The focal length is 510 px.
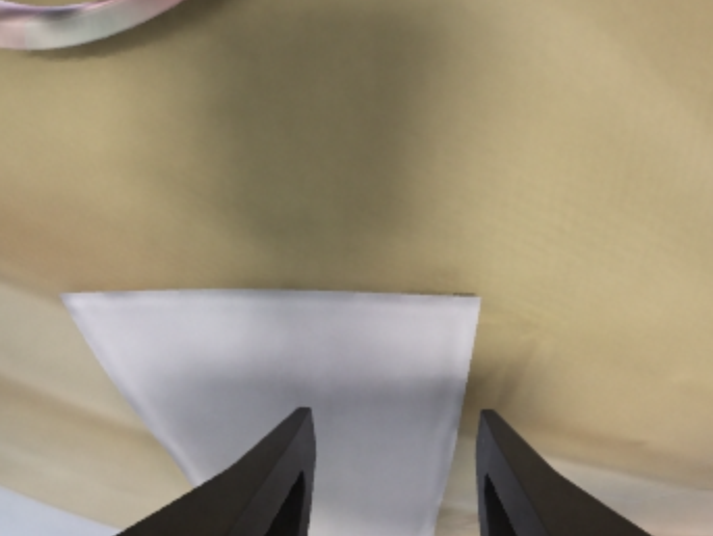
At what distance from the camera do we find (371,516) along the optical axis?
17.8cm

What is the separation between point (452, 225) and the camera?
8.5 cm

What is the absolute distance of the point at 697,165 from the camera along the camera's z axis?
71mm

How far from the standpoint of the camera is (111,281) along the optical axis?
3.92 inches

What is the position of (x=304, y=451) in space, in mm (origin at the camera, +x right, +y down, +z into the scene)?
(-11, 38, 102)

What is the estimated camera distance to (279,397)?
12.3 centimetres

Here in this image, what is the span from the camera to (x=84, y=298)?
0.335 ft

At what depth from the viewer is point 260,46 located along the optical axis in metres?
0.065

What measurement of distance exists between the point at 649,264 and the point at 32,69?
11.4 cm

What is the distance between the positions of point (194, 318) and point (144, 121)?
0.147 feet

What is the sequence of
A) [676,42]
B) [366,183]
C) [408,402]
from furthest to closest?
[408,402] → [366,183] → [676,42]

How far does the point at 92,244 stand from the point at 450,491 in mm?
137

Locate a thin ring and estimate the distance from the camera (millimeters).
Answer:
(44, 34), 55 millimeters

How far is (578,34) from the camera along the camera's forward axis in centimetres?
6.0

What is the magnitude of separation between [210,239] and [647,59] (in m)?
0.077

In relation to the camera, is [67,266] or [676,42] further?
[67,266]

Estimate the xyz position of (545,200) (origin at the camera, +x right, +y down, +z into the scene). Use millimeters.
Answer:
(31, -11, 80)
